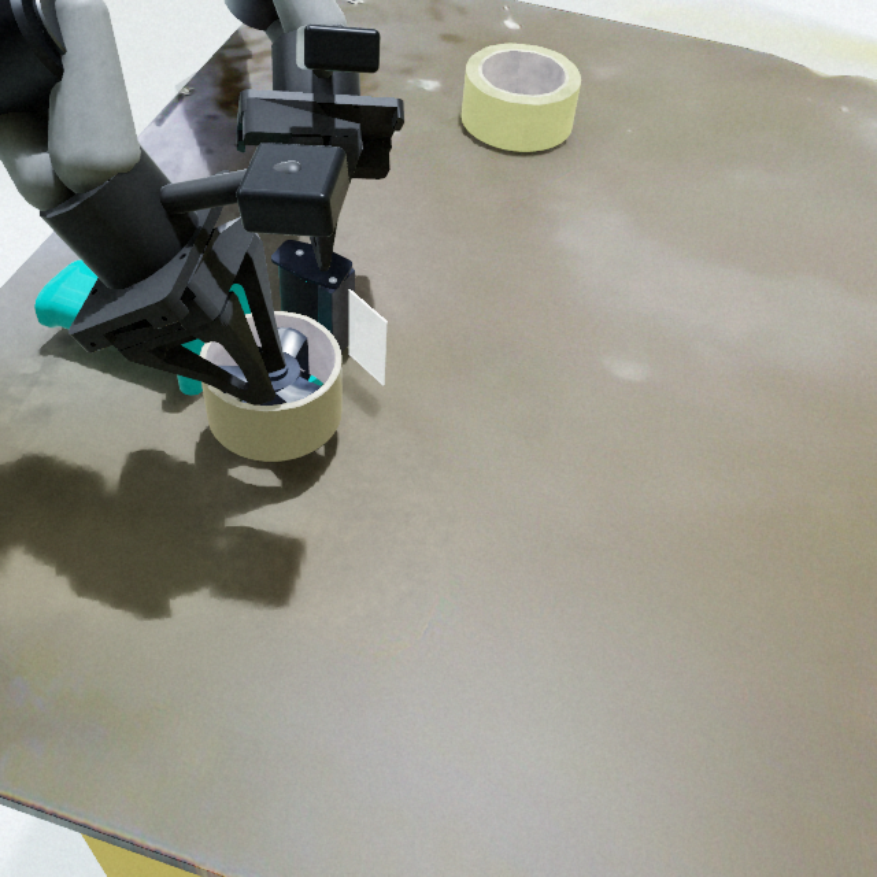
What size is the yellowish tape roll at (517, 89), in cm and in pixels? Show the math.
Real span ≈ 10.0 cm
Opposite edges: (463, 91), (576, 104)
Apparent span = √((576 − 463)² + (104 − 91)²) = 114 px
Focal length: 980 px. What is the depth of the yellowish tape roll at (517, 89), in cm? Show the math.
Depth = focal length × real span / apparent span = 980 × 10.0 / 114 = 86.0 cm
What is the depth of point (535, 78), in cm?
90.6
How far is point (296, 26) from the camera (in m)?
0.615
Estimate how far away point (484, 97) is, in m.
0.844
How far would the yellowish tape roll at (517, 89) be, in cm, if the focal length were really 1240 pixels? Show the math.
Depth = focal length × real span / apparent span = 1240 × 10.0 / 114 = 108.8 cm
